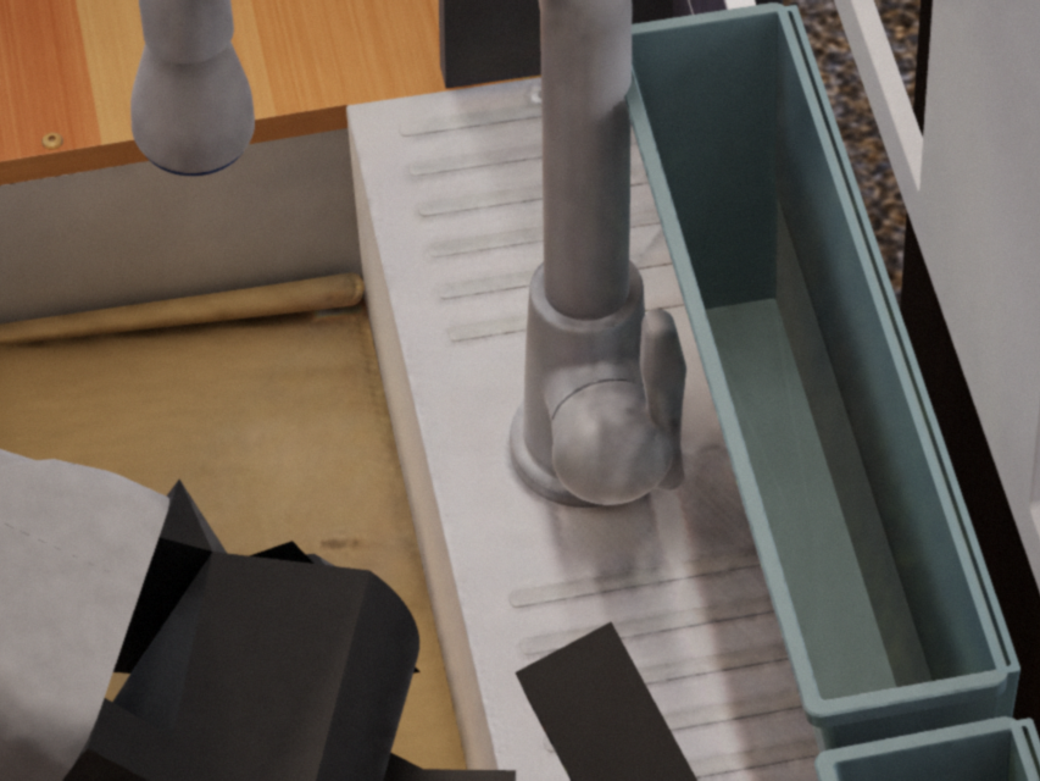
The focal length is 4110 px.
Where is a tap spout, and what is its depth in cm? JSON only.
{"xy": [595, 112], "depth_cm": 116.0}
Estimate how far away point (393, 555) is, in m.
1.39
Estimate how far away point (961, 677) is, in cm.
103.3
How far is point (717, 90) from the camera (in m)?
1.20
